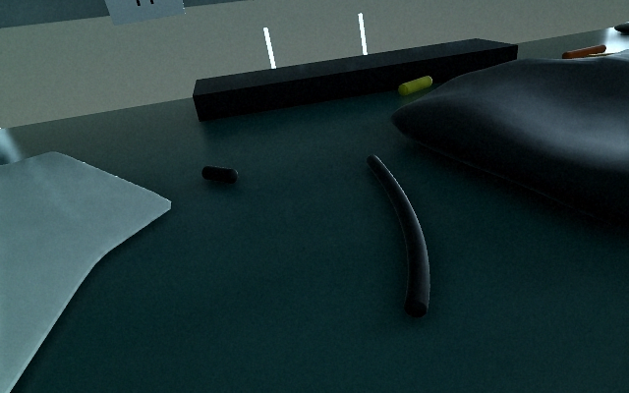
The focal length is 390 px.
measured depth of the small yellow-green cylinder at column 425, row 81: 414 mm
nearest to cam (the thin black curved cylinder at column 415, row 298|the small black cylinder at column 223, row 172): the thin black curved cylinder
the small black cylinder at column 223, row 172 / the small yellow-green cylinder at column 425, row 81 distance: 264 mm
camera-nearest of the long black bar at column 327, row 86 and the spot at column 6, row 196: the spot at column 6, row 196
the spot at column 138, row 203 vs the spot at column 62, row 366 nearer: the spot at column 62, row 366
